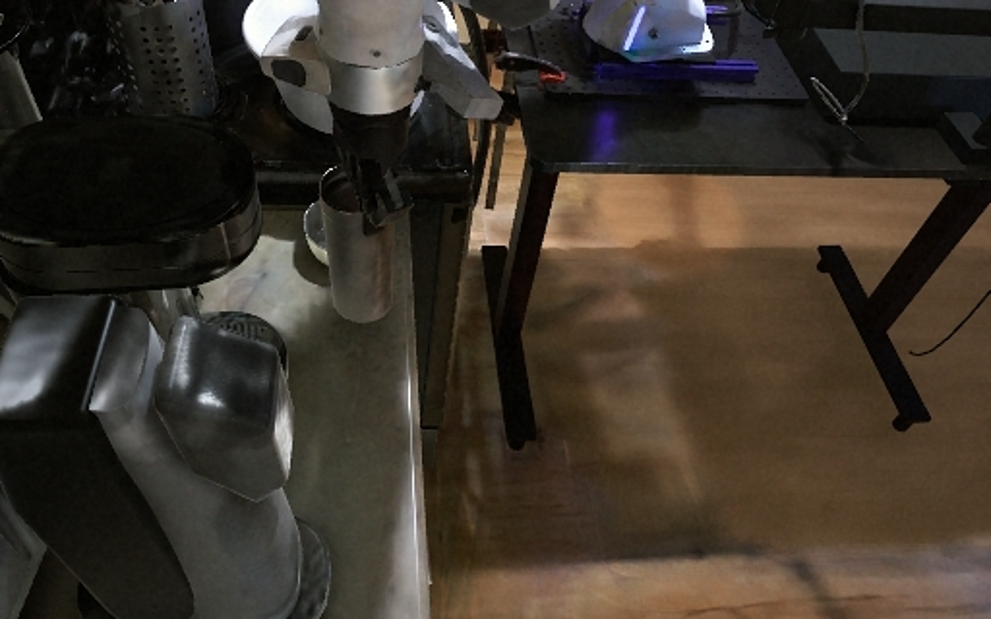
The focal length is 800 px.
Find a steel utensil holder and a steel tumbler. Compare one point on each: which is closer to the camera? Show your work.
Steel utensil holder: pixel (142, 80), depth ≈ 102.8 cm
Steel tumbler: pixel (359, 260), depth ≈ 85.9 cm
Compare the depths: 85.9 < 102.8
Closer: steel tumbler
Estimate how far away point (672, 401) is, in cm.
202.7
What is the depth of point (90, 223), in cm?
63.0
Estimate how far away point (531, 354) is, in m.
2.064
